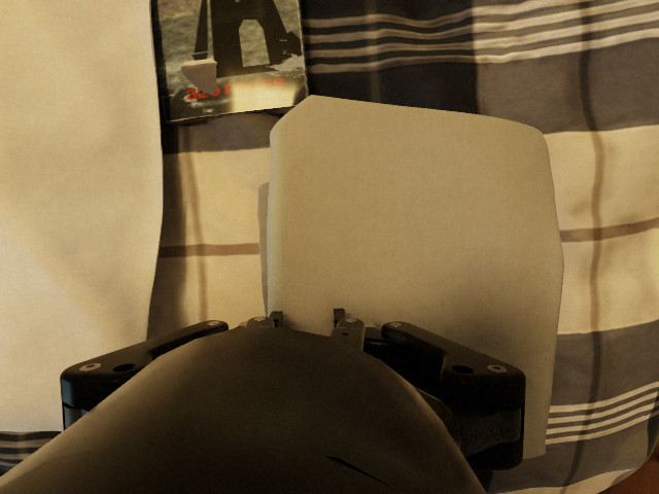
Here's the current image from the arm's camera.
Figure out the depth difference between the spot at (564, 214) and the closer spot at (161, 488) Estimated 8.2 in.
what is distance of the spot at (204, 41) to the camera It's 9.2 in away.
Is the spot at (318, 331) less than 10 in away from where the picture was taken? Yes
Distance between the spot at (204, 41) and the spot at (517, 440) please I get 11.1 in.
What distance separates the spot at (318, 331) from the spot at (196, 232)? It's about 5.6 in.
The spot at (292, 24) — depth? The depth is 9.0 in.
What's the distance to the spot at (196, 232) from the camera position? 10.2 in from the camera.
